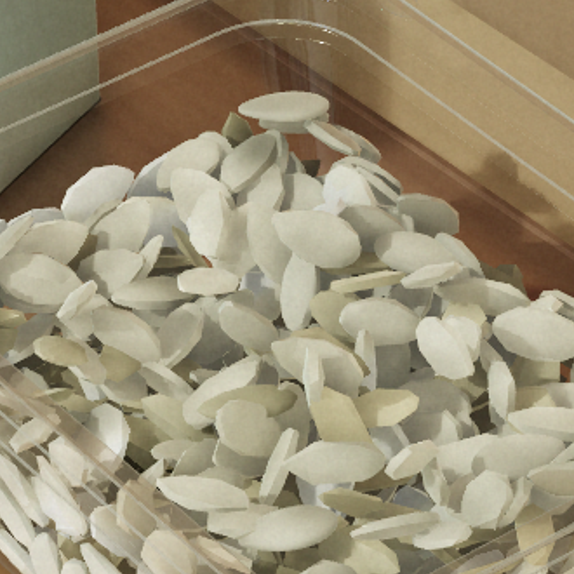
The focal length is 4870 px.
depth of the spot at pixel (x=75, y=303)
92.2cm
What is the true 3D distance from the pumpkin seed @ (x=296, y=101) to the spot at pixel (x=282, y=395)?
8.7cm
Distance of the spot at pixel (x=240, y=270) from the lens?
95.7cm
